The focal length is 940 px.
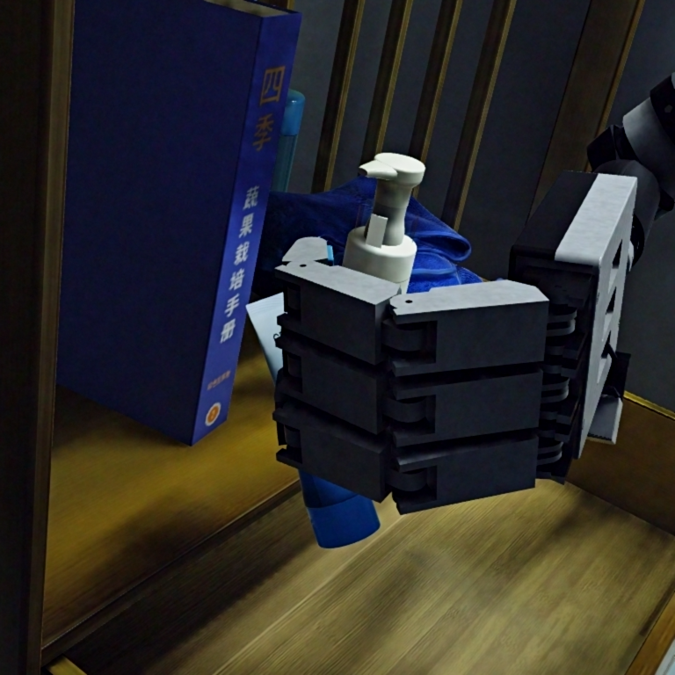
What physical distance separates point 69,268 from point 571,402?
340 mm

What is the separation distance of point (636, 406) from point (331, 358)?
49.3cm

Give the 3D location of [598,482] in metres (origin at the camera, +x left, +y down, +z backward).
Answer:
(-0.235, 0.130, -0.850)

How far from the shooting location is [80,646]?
0.60 metres

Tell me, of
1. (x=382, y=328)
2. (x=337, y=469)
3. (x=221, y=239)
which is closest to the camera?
(x=382, y=328)

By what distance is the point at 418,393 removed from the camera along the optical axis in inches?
14.52

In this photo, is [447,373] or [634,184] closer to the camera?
[447,373]

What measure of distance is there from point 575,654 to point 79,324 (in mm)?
414

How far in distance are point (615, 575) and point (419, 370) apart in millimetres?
475

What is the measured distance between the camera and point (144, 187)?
54.6cm

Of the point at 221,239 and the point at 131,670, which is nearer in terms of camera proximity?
the point at 221,239

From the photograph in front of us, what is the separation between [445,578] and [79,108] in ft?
1.40

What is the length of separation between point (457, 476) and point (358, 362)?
0.06m

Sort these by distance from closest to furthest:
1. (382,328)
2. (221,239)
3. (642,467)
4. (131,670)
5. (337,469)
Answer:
(382,328)
(337,469)
(221,239)
(131,670)
(642,467)

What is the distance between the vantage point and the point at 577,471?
2.816 feet

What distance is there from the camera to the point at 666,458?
80.6 cm

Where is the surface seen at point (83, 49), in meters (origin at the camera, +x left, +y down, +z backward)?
(0.144, -0.163, -0.533)

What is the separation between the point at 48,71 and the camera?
302 mm

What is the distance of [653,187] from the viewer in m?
0.56

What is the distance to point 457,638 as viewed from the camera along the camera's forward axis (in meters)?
0.67

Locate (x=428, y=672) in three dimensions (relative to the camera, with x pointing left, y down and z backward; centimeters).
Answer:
(-6.1, 22.5, -63.2)

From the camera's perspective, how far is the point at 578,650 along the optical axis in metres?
0.68

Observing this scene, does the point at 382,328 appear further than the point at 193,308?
No
